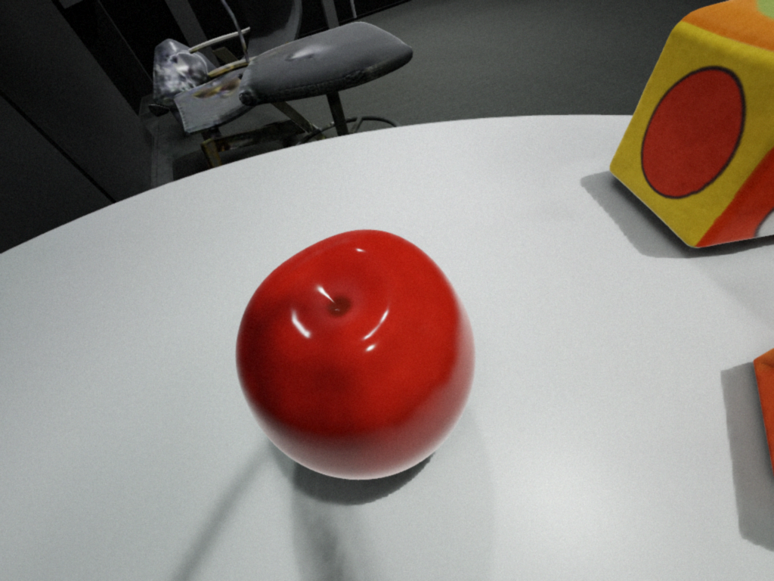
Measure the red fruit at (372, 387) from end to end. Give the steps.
Actual size ≈ 6.6 cm
Opposite edges: (303, 249), (411, 466)
Size in pixels = sqrt((411 - 303)^2 + (466 - 249)^2) = 242 px
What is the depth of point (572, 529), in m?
0.099
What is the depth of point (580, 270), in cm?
15.9
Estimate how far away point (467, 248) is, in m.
0.181
